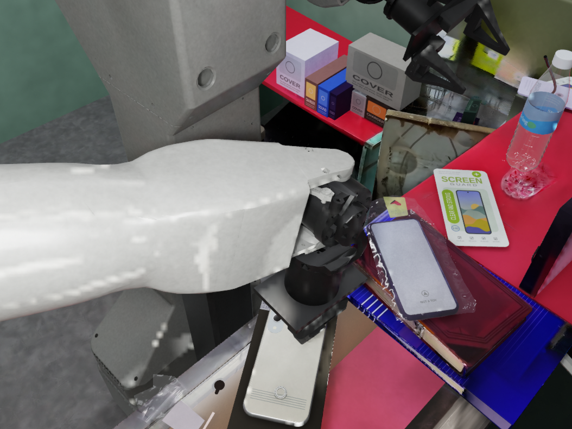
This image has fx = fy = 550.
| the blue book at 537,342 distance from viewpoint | 667 mm. |
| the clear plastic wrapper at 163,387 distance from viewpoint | 642 mm. |
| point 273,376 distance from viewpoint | 624 mm. |
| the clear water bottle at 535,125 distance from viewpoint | 821 mm. |
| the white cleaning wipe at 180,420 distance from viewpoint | 614 mm. |
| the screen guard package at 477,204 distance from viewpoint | 835 mm. |
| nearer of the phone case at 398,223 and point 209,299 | The phone case at 398,223. |
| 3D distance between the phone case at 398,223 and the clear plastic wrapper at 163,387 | 371 mm. |
